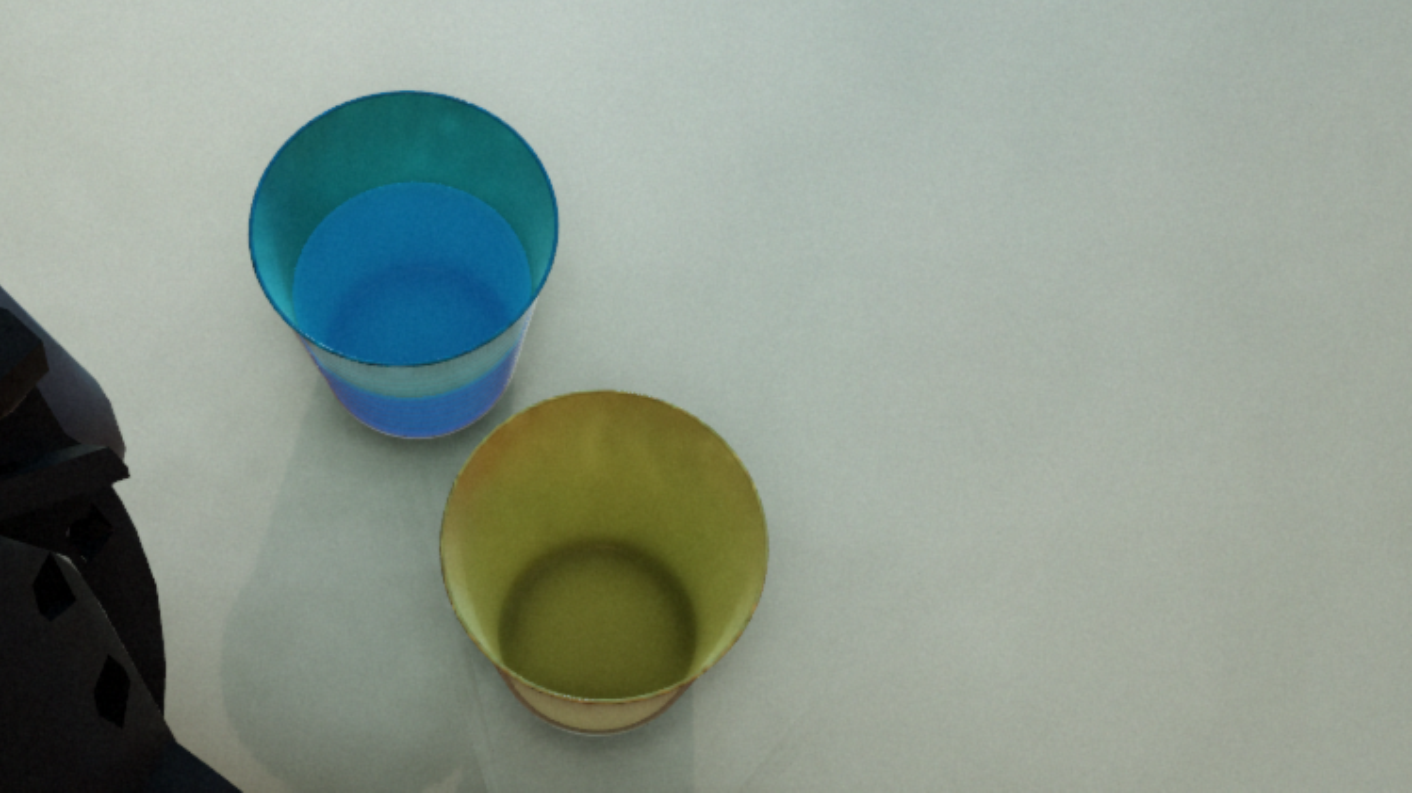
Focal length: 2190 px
Question: How wide does the blue cup at x=391, y=198 measure? (in millimetres)
Answer: Looks like 76 millimetres.

Question: How far is the blue cup at x=391, y=198 from me, looking through this camera? (in millimetres)
Answer: Depth: 589 millimetres.

Question: What's the distance between the yellow cup at x=653, y=567 and the blue cup at x=391, y=198? (in millimetres)
Answer: Somewhere around 122 millimetres.

